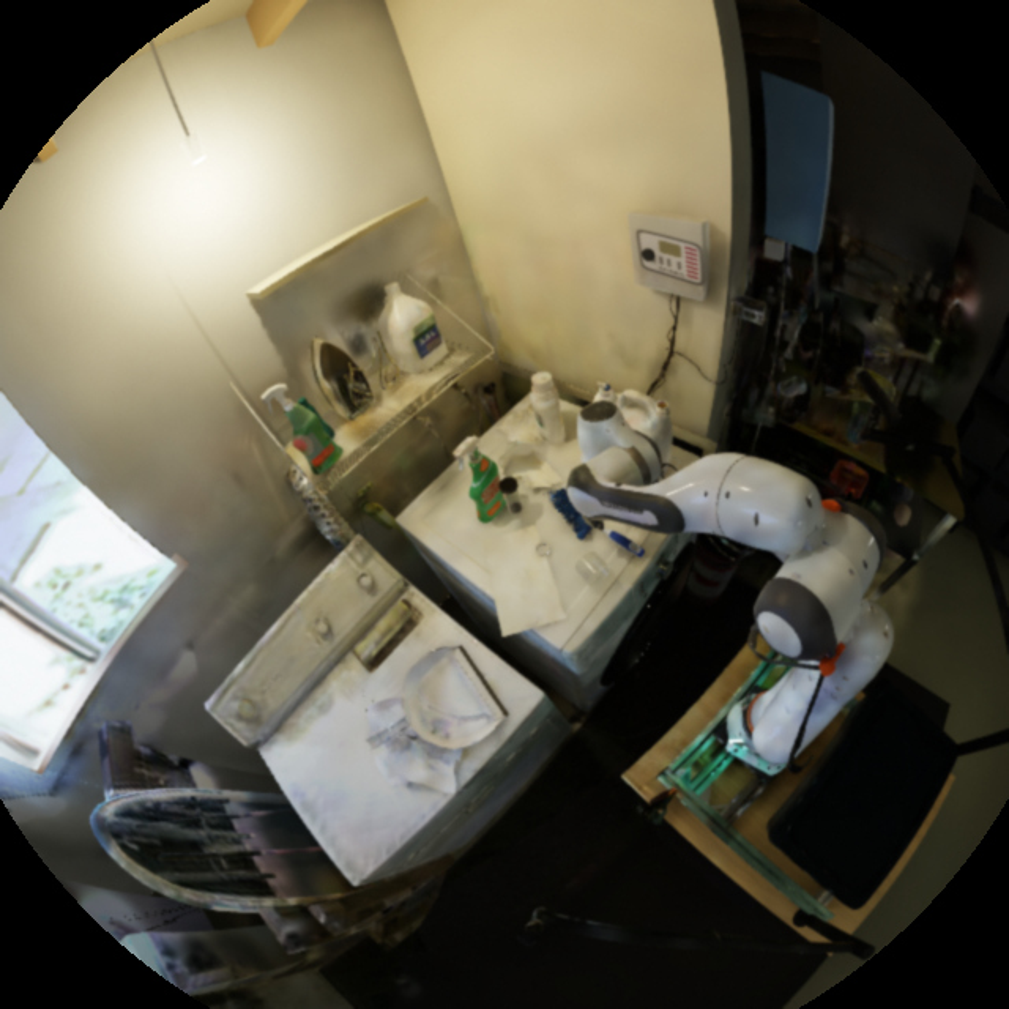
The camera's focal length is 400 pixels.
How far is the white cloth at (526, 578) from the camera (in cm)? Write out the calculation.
Physical size: about 15.0 cm
Opposite edges: (493, 589), (551, 571)
Size in pixels = sqrt((551 - 493)^2 + (589 - 571)^2) = 61 px
Distance from the camera = focal length * physical size / size in pixels = 400 * 15.0 / 61 = 98.4 cm
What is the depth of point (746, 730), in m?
0.668
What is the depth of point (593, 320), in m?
1.135
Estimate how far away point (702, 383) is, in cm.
101.8
